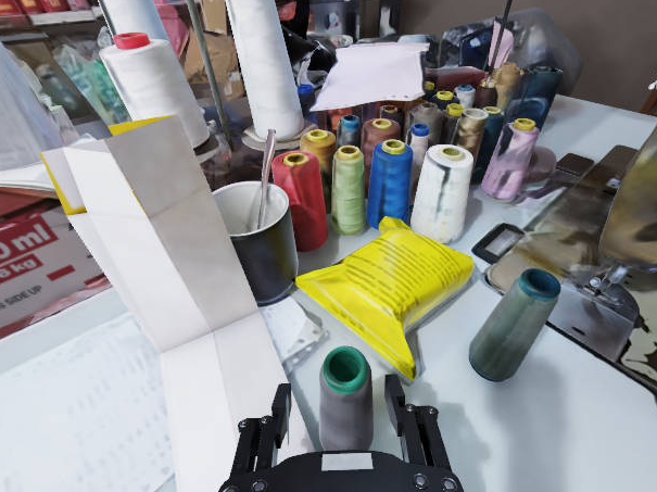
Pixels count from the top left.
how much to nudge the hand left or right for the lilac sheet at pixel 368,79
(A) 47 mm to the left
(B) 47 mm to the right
B
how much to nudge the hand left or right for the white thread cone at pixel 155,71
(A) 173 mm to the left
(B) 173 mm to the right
A
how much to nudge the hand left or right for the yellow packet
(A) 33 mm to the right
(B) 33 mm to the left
A
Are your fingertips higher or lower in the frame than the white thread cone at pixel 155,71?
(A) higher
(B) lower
B
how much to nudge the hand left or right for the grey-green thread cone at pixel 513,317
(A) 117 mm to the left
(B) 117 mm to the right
B
